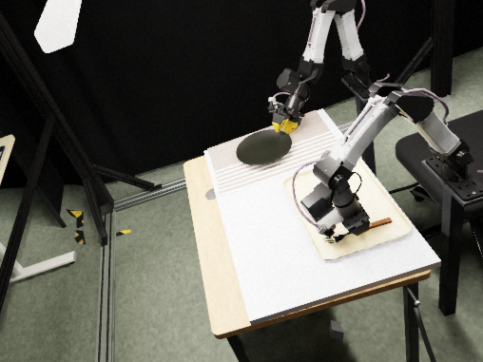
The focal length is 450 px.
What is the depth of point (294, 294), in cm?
118.4
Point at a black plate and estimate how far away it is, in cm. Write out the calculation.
Location: (271, 142)
Edges: (236, 156), (290, 138)
Apparent size = √((290 − 236)² + (156 − 138)²) = 57 px
Physical size ≈ 20.9 cm
Distance from the camera = focal length × physical size / apparent size = 450 × 20.9 / 57 = 165.0 cm
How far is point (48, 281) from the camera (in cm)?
258.2
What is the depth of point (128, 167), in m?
3.008
